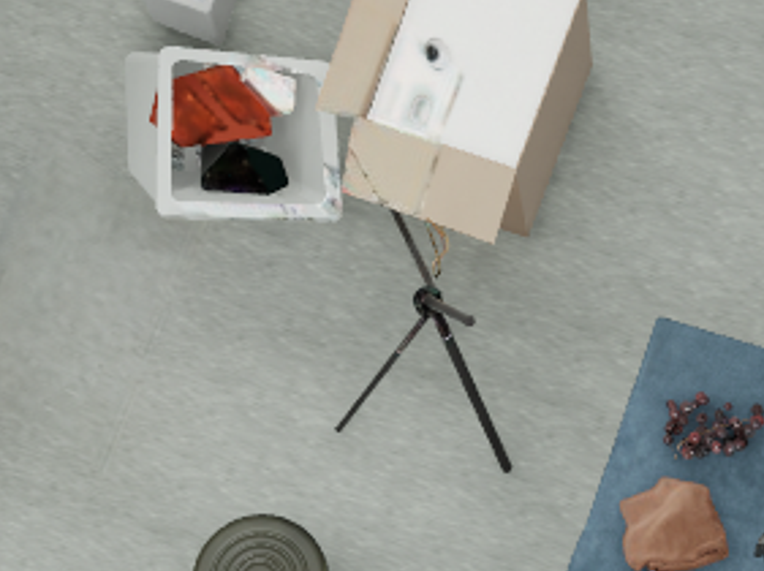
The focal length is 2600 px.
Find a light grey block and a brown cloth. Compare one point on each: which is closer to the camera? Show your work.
Light grey block: pixel (202, 17), depth ≈ 512.3 cm
Brown cloth: pixel (662, 528), depth ≈ 411.7 cm
Depths: 411.7 < 512.3
Answer: brown cloth
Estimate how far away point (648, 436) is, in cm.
418.1
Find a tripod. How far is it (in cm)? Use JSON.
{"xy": [430, 295], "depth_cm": 449.3}
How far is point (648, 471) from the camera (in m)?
4.17
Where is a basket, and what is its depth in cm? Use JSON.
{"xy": [270, 137], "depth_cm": 514.2}
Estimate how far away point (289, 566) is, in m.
4.48
